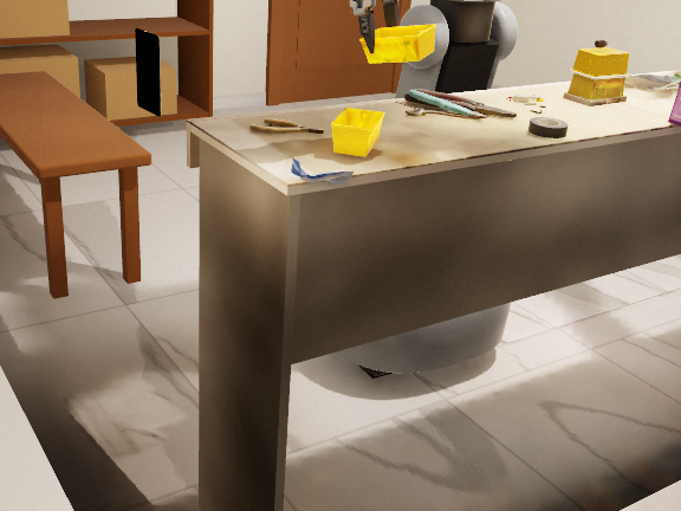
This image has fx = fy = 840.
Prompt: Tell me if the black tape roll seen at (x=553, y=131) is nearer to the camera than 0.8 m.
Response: No

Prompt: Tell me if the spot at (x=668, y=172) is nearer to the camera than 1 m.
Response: No

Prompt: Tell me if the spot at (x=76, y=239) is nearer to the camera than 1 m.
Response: No

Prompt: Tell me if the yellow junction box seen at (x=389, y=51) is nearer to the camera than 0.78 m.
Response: No

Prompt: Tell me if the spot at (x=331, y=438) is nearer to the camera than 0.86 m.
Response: No

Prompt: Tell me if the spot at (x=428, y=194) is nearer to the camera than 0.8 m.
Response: No

